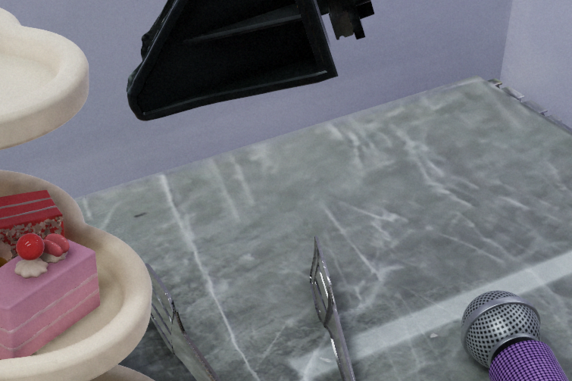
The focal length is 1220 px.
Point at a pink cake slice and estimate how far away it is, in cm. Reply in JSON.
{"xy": [35, 279], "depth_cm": 58.0}
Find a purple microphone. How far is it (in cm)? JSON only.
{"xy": [536, 370], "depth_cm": 71.5}
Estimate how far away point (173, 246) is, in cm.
89.5
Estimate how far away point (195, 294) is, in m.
0.85
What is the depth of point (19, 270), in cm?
58.2
